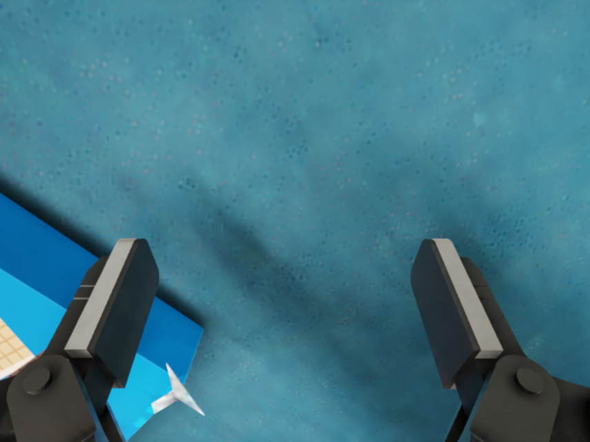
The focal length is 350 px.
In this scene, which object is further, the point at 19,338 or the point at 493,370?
the point at 19,338

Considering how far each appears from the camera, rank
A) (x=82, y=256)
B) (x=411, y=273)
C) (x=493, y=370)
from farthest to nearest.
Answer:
(x=82, y=256)
(x=411, y=273)
(x=493, y=370)

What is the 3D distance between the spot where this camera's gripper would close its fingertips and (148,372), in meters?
0.075

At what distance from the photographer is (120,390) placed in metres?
0.134

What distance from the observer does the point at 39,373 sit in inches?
2.78

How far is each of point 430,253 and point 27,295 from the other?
136 mm

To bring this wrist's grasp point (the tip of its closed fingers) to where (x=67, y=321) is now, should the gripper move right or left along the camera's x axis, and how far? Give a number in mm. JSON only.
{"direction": "left", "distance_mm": 54}

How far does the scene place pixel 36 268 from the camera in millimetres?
127

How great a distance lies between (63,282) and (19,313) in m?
0.017

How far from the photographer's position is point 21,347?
126 mm

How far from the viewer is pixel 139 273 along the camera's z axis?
0.102m

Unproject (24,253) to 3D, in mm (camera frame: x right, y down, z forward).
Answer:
(-102, 12, 129)

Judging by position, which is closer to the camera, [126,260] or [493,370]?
[493,370]

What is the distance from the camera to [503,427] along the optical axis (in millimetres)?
67

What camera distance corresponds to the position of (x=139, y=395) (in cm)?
13.5

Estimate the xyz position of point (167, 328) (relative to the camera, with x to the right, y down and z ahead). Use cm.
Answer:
(-5.5, 4.7, 15.0)

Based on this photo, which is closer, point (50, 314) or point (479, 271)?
point (479, 271)

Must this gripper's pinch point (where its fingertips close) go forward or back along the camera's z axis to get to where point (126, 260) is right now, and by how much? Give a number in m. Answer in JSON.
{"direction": "back", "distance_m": 0.021}

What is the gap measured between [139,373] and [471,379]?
0.114 meters

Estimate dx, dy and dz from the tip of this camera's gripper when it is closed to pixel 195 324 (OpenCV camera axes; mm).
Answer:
(-44, 42, 48)

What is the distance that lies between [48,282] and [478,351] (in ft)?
0.459

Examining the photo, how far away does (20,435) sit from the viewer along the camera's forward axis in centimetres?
6.4

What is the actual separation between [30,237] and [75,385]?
9.3 centimetres

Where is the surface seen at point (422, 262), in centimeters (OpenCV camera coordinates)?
(3.9, 1.3, 10.8)

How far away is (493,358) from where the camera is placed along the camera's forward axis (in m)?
0.082

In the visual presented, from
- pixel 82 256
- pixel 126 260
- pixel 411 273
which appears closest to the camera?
pixel 126 260
